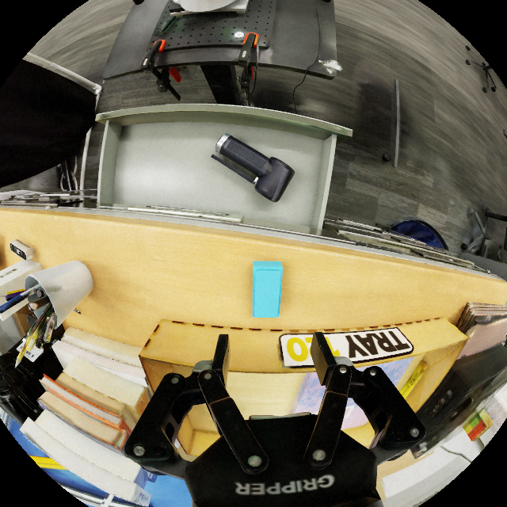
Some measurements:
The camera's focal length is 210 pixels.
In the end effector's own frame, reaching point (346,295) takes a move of 0.108m right, 0.018m down and 0.096m forward.
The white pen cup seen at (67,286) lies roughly 0.253m from the fingertips.
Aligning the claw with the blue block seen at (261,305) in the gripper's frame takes 0.005m left and 0.013m down.
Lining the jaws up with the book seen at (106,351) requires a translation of 0.258m left and 0.123m down.
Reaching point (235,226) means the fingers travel 0.039m left, 0.059m up and 0.158m forward.
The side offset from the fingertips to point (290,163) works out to 0.068m right.
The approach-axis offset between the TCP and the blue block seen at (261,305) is 0.072m.
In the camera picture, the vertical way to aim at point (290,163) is up.
